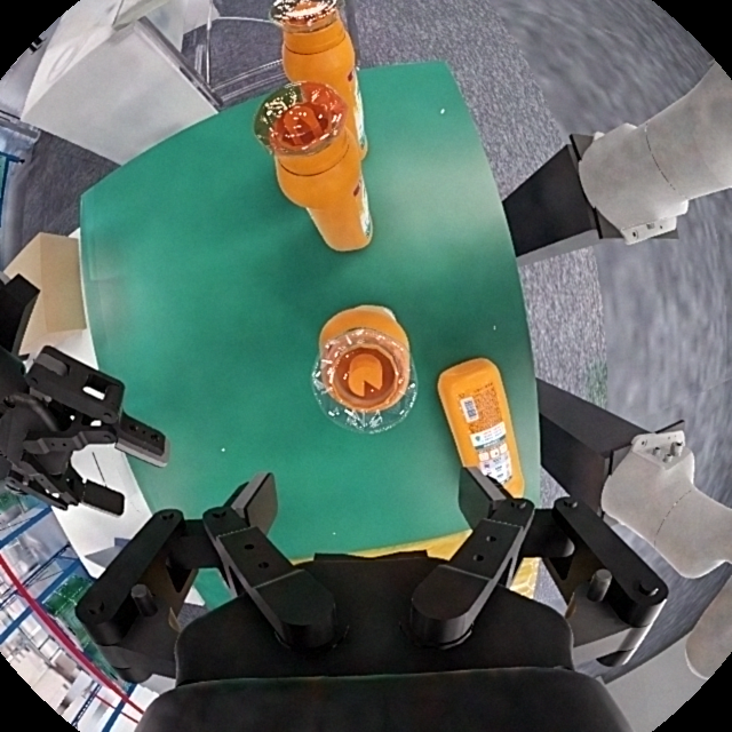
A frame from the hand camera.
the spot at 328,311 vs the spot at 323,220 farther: The spot at 328,311
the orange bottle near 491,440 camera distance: 407 mm
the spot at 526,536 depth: 87 mm
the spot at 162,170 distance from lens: 429 mm
